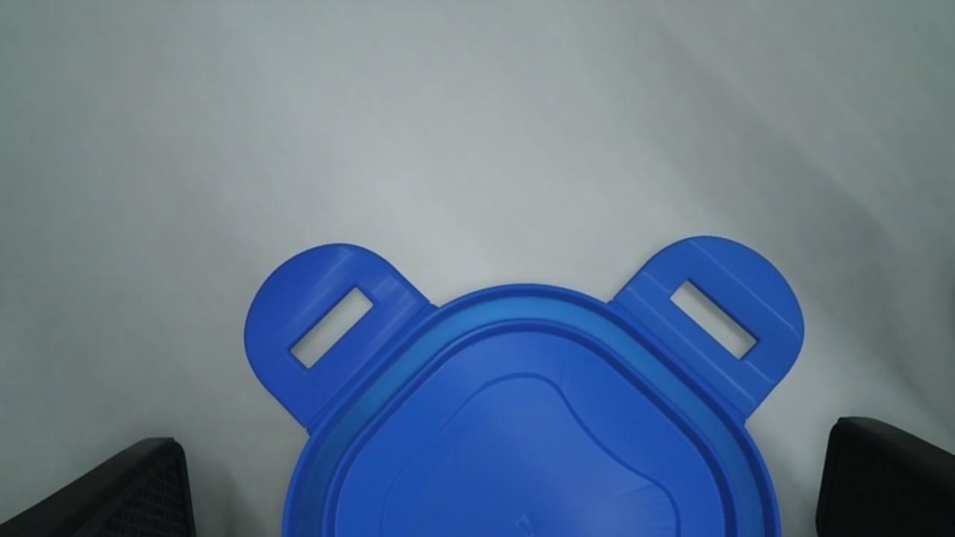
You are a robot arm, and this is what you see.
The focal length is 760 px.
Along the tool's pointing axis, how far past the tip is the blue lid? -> 1.0in
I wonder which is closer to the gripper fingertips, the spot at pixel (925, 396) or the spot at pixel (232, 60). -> The spot at pixel (925, 396)
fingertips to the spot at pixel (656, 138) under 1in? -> No
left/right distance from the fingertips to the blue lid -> Right 0.3in
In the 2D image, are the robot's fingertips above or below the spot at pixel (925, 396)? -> Below
